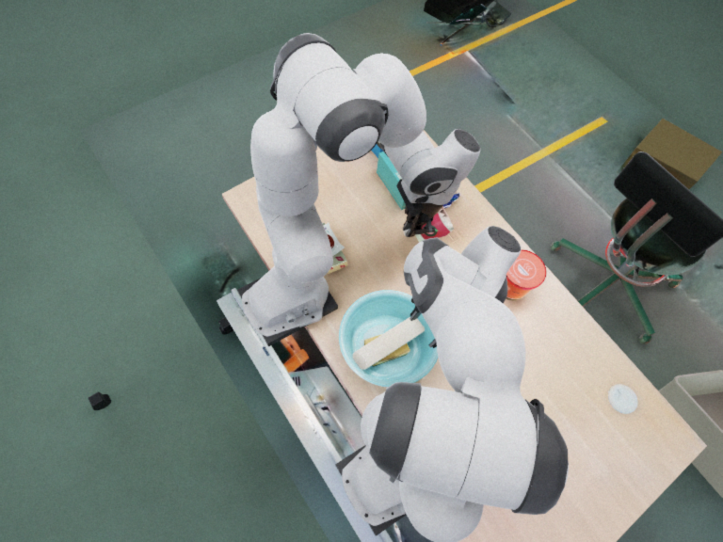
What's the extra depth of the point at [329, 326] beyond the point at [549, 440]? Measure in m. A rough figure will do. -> Approx. 0.8 meters.
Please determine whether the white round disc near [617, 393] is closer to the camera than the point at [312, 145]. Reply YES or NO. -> NO.
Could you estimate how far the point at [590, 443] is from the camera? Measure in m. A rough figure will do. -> Approx. 1.3 meters.
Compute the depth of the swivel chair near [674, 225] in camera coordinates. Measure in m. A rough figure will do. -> Approx. 1.4 meters.
